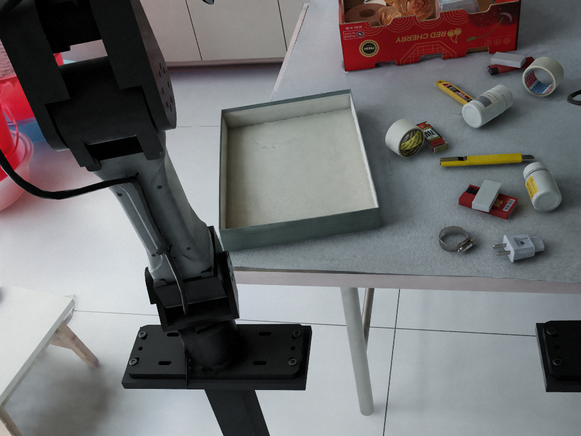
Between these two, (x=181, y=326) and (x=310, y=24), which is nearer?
(x=181, y=326)

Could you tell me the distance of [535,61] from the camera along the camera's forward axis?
1.094 meters

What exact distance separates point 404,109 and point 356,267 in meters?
0.354

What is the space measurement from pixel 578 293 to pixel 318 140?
449 millimetres

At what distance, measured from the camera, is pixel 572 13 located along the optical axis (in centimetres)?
128.1

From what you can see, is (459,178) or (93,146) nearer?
(93,146)

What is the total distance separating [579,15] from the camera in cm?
127.2

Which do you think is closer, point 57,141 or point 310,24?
point 57,141

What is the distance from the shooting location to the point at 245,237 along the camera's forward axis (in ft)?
3.070

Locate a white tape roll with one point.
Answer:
[409, 147]

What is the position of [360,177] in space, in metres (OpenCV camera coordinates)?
(0.100, -0.058, 1.019)

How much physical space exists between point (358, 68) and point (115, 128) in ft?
2.631

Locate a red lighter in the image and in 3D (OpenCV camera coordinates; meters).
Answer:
(491, 69), at (0.332, -0.245, 1.165)

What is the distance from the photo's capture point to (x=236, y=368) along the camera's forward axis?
2.541 ft

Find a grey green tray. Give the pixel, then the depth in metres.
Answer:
[290, 179], 1.038 metres

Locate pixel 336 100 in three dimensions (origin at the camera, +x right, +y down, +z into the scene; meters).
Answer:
(0.075, -0.191, 1.145)

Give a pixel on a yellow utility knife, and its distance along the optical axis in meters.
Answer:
[519, 158], 0.989 meters

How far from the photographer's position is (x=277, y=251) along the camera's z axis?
94.3 cm

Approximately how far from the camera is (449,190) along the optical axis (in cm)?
97.9

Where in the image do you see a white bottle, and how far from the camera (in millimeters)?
(545,199), 904 millimeters

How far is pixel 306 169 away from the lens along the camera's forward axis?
1049 mm

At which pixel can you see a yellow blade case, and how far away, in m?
[443, 86], 1.155 m
